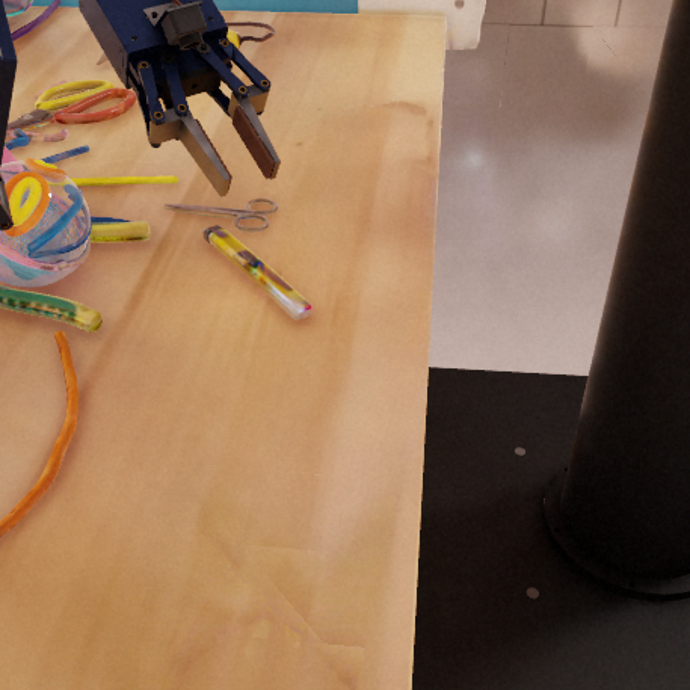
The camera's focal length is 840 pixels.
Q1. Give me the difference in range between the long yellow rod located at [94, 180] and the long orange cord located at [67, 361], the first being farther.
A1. 7.6 inches

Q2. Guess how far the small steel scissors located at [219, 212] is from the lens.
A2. 26.1 inches

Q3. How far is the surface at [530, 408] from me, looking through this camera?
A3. 40.9 inches

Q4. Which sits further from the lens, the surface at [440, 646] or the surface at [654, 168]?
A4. the surface at [440, 646]

